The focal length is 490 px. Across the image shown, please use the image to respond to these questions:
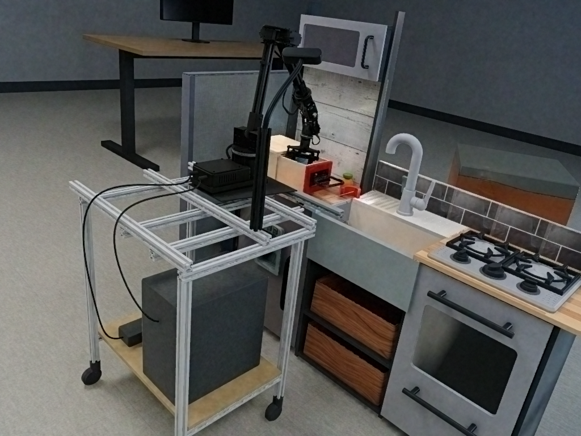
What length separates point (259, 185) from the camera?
100.0 cm

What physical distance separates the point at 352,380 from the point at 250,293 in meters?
0.50

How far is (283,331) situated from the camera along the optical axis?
1227 mm

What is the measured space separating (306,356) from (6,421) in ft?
2.75

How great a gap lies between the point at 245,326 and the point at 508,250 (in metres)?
0.67

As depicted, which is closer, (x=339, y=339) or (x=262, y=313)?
(x=262, y=313)

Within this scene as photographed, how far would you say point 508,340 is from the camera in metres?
1.04

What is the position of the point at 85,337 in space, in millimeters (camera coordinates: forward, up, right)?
(1559, -383, -655)

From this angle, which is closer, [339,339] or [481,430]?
[481,430]

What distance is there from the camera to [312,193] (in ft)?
4.81

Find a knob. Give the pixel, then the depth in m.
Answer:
[497, 270], 1.075 m

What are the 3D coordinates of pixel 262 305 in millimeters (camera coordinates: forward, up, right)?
(1187, -214, -69)

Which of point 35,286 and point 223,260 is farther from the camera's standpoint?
point 35,286

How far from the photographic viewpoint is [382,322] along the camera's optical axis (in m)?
1.31

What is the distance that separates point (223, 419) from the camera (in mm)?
1317

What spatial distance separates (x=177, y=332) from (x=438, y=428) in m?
0.72

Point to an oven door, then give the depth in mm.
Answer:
(451,386), 1181 mm

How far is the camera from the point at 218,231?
107.9 centimetres

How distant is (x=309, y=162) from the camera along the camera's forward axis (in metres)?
1.47

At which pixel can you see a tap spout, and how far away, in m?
(409, 139), 1.318 m
